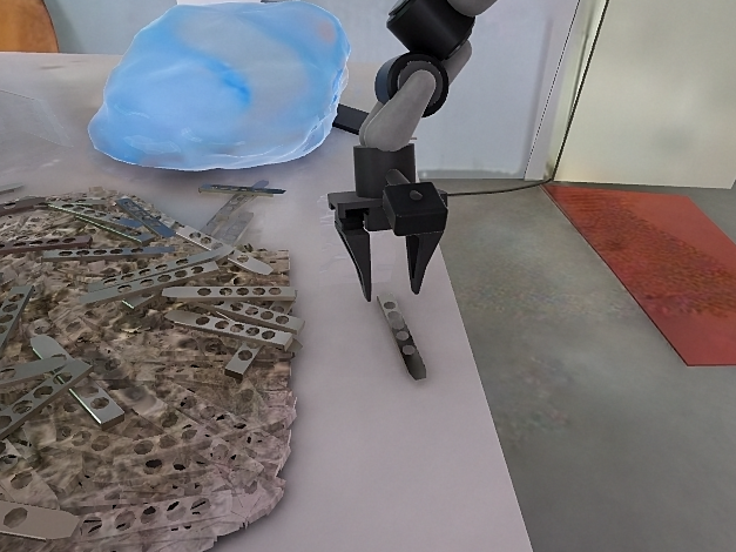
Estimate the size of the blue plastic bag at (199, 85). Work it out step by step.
Physical size ≈ 35.8 cm
Endpoints: (104, 87), (347, 83)
Size in pixels = √((347 − 104)² + (87 − 83)²) = 243 px
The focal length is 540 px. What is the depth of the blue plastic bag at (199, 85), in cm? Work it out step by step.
Depth = focal length × physical size / size in pixels = 540 × 35.8 / 243 = 79.6 cm
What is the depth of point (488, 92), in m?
2.39
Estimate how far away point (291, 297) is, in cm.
52.4
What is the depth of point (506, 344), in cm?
163.2
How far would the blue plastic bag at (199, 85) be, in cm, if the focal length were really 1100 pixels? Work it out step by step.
Depth = focal length × physical size / size in pixels = 1100 × 35.8 / 243 = 162.1 cm
